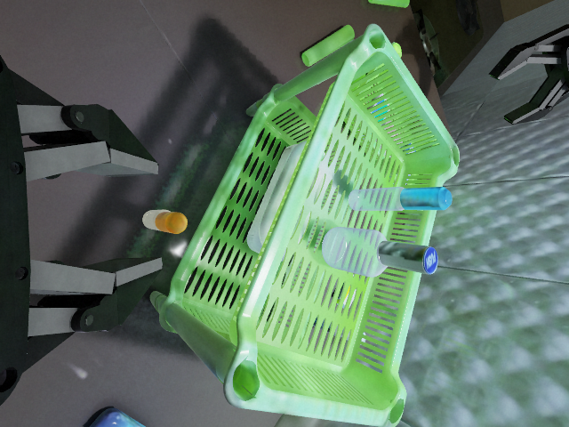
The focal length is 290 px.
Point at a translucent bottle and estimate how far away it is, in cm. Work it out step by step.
Pixel: (347, 244)
Opposite edges: (353, 273), (357, 228)
Size in pixels = √((357 − 353)² + (273 − 228)²) = 45 px
Physical size ≈ 3.9 cm
Depth = focal length × physical size / size in pixels = 290 × 3.9 / 45 = 25.1 cm
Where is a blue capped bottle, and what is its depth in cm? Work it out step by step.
Pixel: (368, 197)
Opposite edges: (376, 188), (376, 210)
Size in pixels = 210 − 188 = 22 px
Physical size ≈ 2.1 cm
Depth = focal length × physical size / size in pixels = 290 × 2.1 / 22 = 27.7 cm
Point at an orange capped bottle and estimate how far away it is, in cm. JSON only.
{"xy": [147, 220], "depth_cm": 29.9}
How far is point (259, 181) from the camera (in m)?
0.392
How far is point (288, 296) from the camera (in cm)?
24.9
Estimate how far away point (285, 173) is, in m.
0.359
